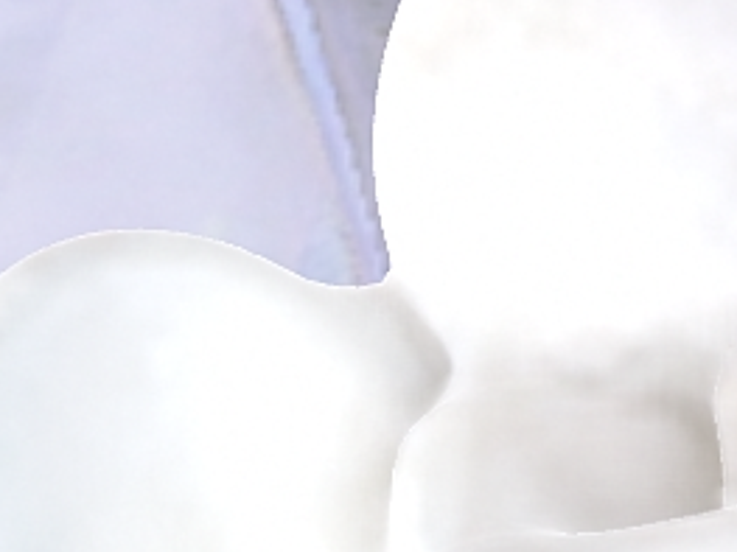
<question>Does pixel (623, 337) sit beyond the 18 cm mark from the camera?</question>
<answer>no</answer>
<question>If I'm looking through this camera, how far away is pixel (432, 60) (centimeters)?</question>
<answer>14.3</answer>
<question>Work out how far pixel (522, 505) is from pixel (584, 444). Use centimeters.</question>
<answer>0.9</answer>
